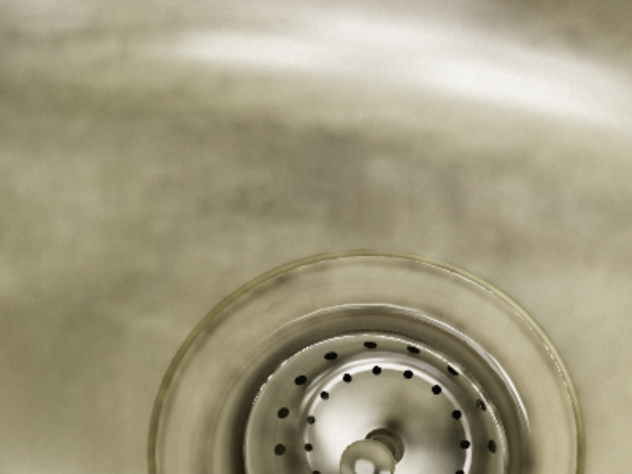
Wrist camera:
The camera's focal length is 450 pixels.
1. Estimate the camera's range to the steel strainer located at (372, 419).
13.8 centimetres
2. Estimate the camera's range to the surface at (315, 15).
12.0 centimetres
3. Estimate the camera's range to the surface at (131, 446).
11.2 centimetres
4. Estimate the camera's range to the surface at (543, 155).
11.6 centimetres
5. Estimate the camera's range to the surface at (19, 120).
15.0 centimetres
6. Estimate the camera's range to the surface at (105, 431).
11.4 centimetres
